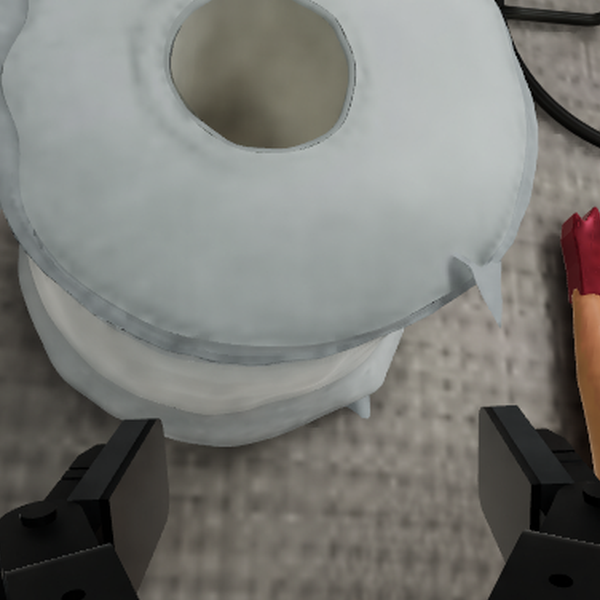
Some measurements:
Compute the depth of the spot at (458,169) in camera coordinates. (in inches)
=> About 6.5 inches
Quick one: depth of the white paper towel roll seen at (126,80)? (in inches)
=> About 6.1 inches
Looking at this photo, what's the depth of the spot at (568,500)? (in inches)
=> About 4.2 inches
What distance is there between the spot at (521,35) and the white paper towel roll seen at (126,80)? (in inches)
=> About 8.2 inches
